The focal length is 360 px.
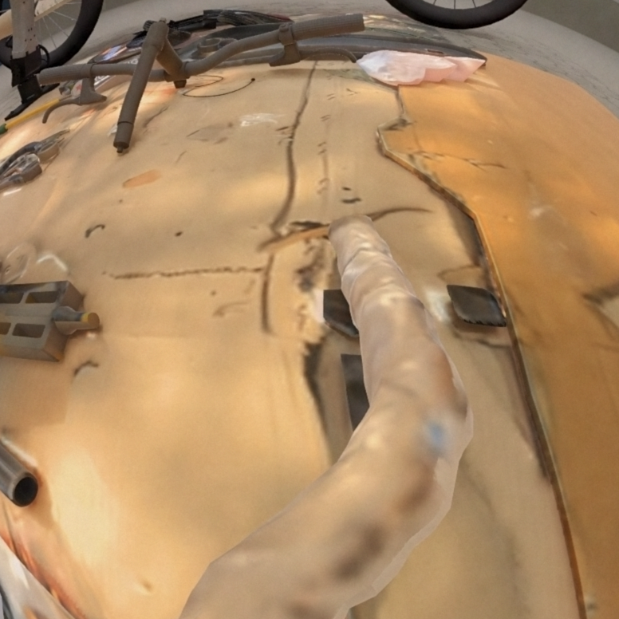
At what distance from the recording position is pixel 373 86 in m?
0.478

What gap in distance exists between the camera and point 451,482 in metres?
0.095

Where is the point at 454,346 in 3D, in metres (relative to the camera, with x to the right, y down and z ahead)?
(0.097, 0.024, 0.225)

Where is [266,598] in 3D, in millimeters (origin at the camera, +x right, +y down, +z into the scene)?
(-13, 63, 61)

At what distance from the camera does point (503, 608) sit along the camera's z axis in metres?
0.128

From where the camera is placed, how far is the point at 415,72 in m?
0.460

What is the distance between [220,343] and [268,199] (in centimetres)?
14.7

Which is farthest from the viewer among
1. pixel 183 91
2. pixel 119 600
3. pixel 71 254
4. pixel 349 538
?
pixel 183 91

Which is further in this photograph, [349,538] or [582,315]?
[582,315]

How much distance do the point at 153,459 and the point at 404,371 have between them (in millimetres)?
163

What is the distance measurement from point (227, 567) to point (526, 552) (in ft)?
0.598

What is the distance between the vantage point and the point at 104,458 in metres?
0.192

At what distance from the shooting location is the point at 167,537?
0.543 ft

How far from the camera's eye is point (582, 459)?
165 millimetres

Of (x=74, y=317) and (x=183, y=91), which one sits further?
(x=183, y=91)

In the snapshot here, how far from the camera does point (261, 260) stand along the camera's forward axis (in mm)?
273

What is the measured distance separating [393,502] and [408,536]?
11 millimetres
